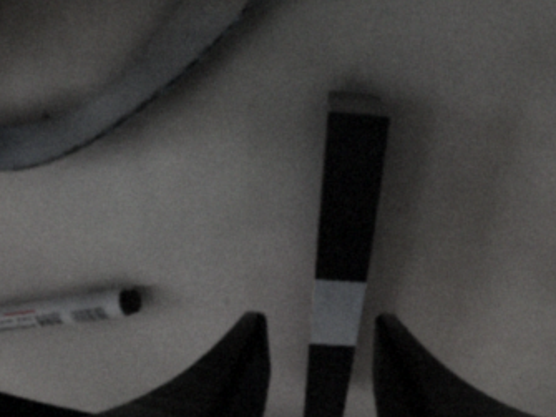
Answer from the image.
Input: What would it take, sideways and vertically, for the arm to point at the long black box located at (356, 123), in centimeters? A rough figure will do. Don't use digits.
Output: Right: one centimetre / up: six centimetres
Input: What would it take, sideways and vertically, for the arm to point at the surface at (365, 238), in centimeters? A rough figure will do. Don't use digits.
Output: Right: one centimetre / up: two centimetres
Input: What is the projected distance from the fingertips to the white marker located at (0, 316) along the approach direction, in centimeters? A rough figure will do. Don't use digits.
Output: Six centimetres
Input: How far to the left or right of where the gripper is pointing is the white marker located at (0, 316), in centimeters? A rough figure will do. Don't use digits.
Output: Left: seventeen centimetres
